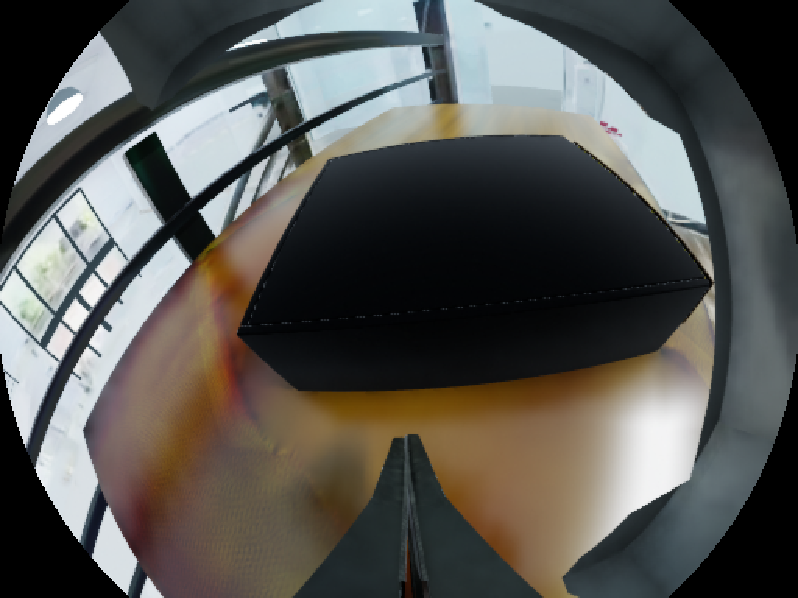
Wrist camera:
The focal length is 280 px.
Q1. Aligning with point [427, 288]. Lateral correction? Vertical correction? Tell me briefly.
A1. Correction is 0.4 in right and 1.8 in up.

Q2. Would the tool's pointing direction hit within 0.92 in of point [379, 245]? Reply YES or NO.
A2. NO

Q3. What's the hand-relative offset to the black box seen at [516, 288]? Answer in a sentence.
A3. 1.7 in right, 1.9 in up and 1.3 in forward to get there.

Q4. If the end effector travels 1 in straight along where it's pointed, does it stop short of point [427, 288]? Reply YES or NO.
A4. YES

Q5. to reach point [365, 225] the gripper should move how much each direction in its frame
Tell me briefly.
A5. Looks like 0.8 in left, 2.5 in up and 3.6 in forward.

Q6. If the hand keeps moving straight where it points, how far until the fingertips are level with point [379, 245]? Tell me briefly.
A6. Estimated 2.8 in.

